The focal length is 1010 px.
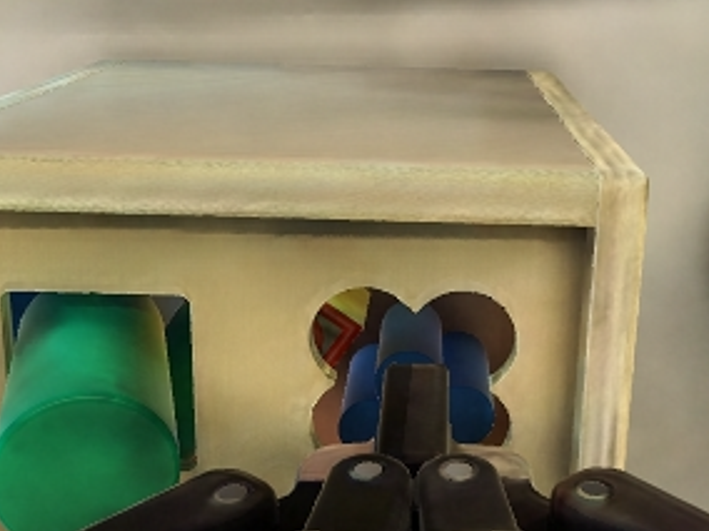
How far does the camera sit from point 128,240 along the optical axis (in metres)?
0.187

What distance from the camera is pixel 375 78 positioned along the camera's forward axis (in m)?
0.276

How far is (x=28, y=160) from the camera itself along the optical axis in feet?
0.572

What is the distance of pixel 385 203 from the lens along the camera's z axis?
17.1 centimetres

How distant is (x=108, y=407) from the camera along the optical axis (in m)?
0.164

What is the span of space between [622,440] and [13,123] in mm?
133

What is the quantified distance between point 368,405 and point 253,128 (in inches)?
4.13

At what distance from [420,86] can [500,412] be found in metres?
0.115

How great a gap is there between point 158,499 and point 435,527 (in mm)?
37

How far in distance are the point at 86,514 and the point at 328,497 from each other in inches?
2.10

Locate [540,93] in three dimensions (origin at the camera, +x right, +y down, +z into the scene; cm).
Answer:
(4.8, -4.4, 25.4)

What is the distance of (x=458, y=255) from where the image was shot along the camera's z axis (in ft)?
0.602

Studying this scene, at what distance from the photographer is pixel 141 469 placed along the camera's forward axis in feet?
0.553

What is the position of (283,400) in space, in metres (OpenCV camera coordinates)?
(-0.013, 0.026, 0.195)

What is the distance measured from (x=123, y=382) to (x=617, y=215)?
0.087 meters

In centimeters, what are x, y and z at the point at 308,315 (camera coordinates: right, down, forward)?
(-0.8, 0.9, 18.9)

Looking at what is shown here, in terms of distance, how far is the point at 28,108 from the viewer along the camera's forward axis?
22.1 centimetres

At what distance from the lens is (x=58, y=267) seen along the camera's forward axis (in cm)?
19.0
